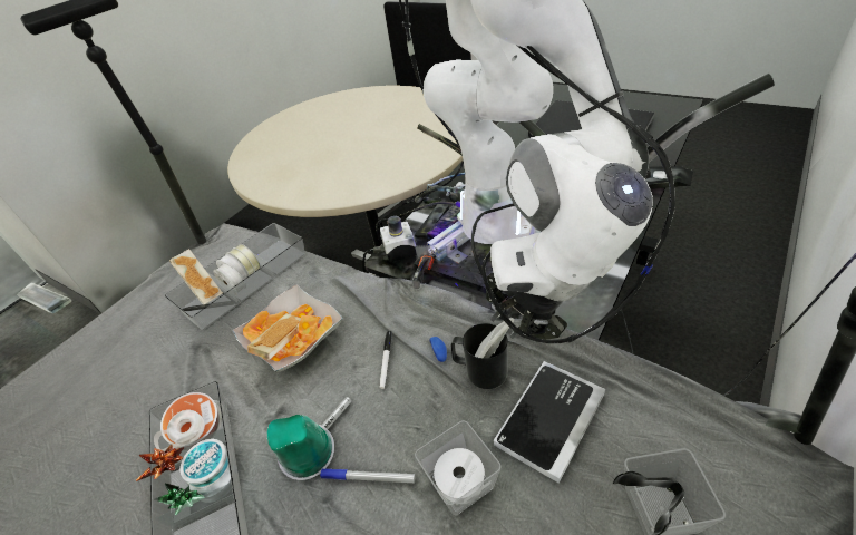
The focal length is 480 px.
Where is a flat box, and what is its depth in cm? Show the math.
Position in the image: (551, 415)
Edge pixels: (517, 402), (582, 436)
Span in the image = √((582 − 517)² + (436 − 402)²) = 73 px
Actual span ≈ 12.2 cm
Distance from the camera = focal length × actual span / span in the image = 480 × 12.2 / 73 = 80.2 cm
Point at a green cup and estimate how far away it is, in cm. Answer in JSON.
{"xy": [309, 446], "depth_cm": 78.2}
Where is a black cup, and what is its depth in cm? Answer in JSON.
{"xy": [495, 365], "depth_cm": 86.4}
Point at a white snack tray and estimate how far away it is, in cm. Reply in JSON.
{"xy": [294, 301], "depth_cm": 112.1}
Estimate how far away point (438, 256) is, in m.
1.179
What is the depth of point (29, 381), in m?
1.082
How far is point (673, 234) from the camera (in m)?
2.239
